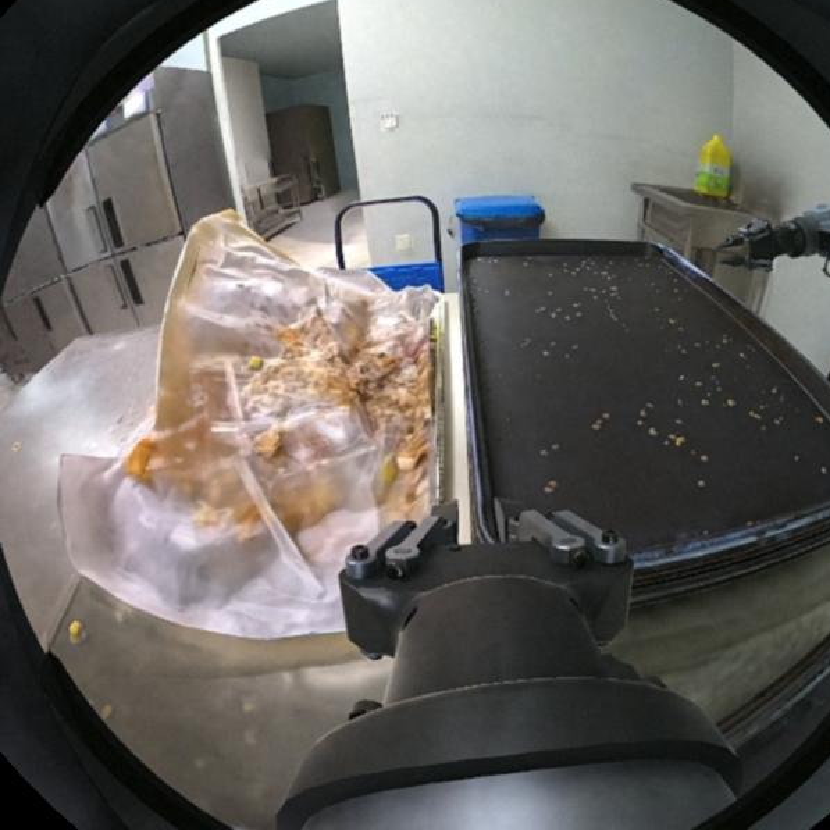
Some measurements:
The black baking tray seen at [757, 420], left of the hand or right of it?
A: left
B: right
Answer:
B
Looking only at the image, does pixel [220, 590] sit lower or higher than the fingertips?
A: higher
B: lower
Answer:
B
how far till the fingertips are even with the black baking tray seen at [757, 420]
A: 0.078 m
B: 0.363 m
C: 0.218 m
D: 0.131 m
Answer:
A
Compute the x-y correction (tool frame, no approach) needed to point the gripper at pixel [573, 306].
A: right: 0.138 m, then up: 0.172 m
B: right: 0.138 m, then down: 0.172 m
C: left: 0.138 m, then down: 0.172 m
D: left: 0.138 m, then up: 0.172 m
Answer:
A
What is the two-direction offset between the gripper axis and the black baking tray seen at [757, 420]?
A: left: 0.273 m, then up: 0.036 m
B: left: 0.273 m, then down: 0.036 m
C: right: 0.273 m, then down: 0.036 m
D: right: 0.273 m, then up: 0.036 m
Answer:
D
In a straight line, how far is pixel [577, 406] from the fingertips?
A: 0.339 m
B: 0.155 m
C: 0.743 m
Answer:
B
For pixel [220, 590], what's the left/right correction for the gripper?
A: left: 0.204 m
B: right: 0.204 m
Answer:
A
